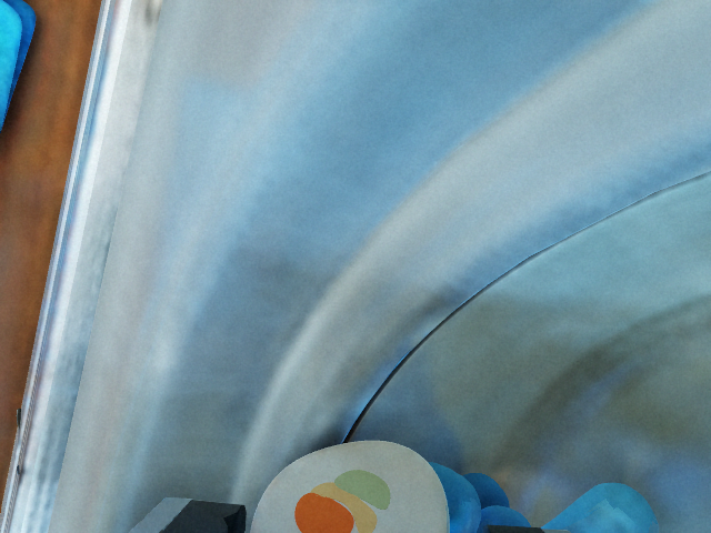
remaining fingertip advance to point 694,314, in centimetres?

3.7 cm

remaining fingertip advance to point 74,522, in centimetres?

1.6 cm

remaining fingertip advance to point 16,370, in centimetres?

5.5 cm

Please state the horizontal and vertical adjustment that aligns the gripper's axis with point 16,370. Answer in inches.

left: 4.6 in, up: 0.9 in

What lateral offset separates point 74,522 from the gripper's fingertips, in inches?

left: 2.7 in

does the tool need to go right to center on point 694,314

yes

